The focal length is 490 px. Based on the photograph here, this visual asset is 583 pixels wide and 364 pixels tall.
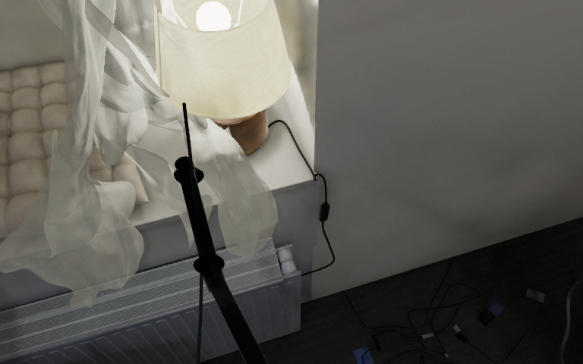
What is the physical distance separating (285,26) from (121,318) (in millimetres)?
712

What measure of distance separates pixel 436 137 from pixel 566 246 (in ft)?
3.285

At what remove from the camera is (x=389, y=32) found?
779mm

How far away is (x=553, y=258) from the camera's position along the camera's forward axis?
67.56 inches

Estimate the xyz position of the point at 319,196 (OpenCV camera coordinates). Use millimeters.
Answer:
(64, 34, 1119)

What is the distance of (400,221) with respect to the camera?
1.356 metres

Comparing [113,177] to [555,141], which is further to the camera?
[555,141]

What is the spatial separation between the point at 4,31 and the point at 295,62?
64.7cm

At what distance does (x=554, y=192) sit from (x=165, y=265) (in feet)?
3.926

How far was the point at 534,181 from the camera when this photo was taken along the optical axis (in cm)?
141.7

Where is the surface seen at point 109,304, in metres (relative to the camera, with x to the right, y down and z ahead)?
(-0.406, 0.274, 1.088)

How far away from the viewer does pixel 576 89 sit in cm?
108.5

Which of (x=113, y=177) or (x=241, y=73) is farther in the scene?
(x=113, y=177)

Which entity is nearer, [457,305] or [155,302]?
[155,302]

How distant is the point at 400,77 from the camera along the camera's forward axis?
87.5 cm

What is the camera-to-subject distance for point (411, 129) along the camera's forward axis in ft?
3.332

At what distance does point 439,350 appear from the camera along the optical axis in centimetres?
154.6
